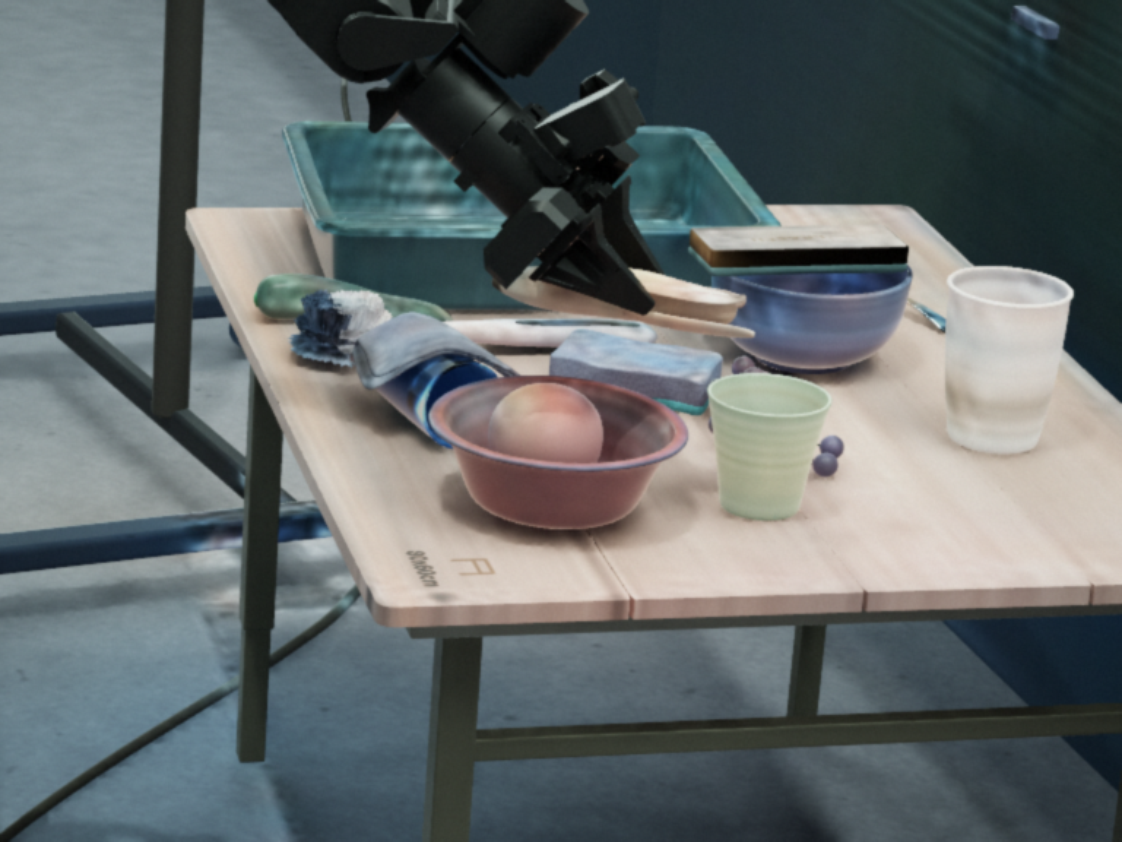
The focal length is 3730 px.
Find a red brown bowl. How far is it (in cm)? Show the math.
Position in the image: (497, 480)
Edges: (454, 452), (679, 452)
Apparent size = 679 - 454 = 225 px
True size ≈ 14.0 cm
Distance from the camera = focal length × true size / apparent size = 3730 × 14.0 / 225 = 232.1 cm
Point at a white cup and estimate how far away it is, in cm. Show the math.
Position in the image: (1016, 363)
Edges: (1004, 454), (1010, 267)
Apparent size = √((1010 - 1004)² + (454 - 267)²) = 187 px
True size ≈ 13.1 cm
Distance from the camera = focal length × true size / apparent size = 3730 × 13.1 / 187 = 261.3 cm
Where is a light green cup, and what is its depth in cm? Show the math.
Position in the image: (767, 453)
Edges: (714, 446), (816, 446)
Apparent size = 816 - 714 = 102 px
True size ≈ 6.5 cm
Distance from the camera = focal length × true size / apparent size = 3730 × 6.5 / 102 = 237.7 cm
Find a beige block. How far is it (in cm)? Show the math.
Position in the image: (780, 244)
Edges: (688, 252), (908, 248)
Apparent size = √((908 - 688)² + (252 - 248)²) = 220 px
True size ≈ 15.7 cm
Distance from the camera = focal length × true size / apparent size = 3730 × 15.7 / 220 = 266.2 cm
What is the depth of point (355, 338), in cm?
260.1
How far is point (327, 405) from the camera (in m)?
2.524
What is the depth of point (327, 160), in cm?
292.1
